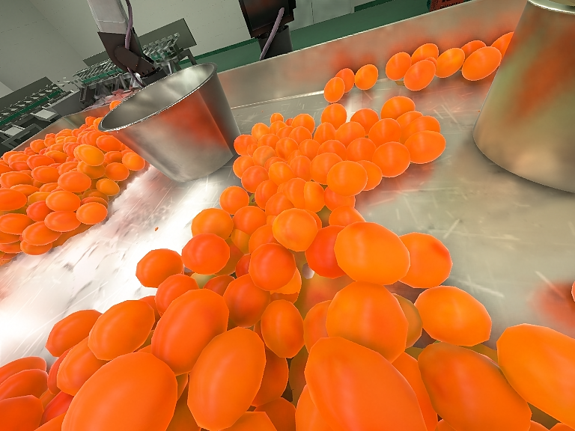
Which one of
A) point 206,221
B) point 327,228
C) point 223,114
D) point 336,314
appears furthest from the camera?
point 223,114

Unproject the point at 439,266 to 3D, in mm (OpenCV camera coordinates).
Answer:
(77, 26, 91)

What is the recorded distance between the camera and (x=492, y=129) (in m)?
0.139

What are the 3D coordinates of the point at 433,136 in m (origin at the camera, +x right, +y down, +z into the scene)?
(0.119, -0.064, 0.147)

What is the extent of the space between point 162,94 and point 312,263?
13.42 inches

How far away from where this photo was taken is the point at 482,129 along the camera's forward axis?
149 millimetres

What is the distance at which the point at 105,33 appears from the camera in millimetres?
370

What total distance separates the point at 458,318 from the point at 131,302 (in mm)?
167

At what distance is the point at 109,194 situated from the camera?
279mm

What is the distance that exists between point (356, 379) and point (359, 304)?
0.023 meters

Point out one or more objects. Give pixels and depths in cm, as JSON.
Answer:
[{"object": "metal container", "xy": [168, 129], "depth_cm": 18.8}]

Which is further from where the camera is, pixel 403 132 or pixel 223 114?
pixel 223 114

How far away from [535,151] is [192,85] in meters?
0.379

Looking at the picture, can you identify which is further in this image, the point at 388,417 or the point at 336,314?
the point at 336,314

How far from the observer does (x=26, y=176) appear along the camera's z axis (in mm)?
277

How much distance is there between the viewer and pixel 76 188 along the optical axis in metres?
0.249

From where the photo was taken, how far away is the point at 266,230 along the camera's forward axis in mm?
136

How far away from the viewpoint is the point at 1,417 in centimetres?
8.0
